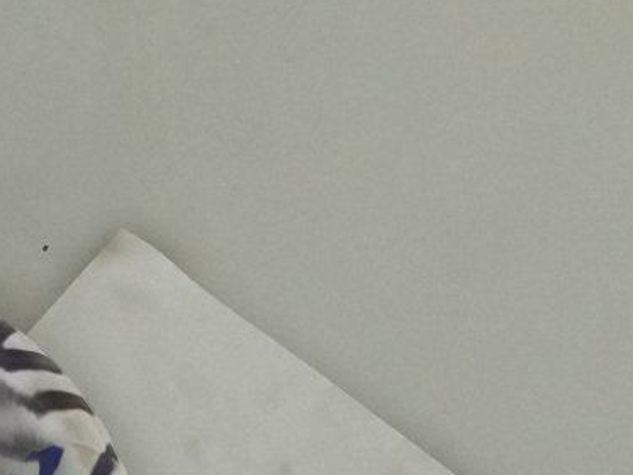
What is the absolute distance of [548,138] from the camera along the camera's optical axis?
1.262 feet

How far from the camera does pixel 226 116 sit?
34.7 centimetres

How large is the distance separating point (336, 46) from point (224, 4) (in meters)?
0.04

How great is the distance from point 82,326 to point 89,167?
0.04 meters

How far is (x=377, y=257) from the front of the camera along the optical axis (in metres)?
0.35

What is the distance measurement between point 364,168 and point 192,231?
0.06 m

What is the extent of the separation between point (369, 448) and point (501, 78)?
0.13 metres

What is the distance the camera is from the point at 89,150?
12.94 inches

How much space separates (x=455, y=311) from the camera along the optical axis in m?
0.35

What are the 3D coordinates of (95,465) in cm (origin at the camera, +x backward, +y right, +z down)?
(-26.4, -4.8, 4.9)

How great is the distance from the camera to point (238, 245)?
13.18 inches

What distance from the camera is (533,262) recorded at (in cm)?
36.7

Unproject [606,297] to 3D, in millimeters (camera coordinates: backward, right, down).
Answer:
(-372, 88, 18)

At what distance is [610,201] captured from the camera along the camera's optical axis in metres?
0.39

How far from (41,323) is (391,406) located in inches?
3.82

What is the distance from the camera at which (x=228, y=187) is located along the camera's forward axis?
1.114 ft

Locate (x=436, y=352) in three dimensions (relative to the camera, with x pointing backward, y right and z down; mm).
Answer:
(-345, 34, 32)

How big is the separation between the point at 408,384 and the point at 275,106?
0.09m
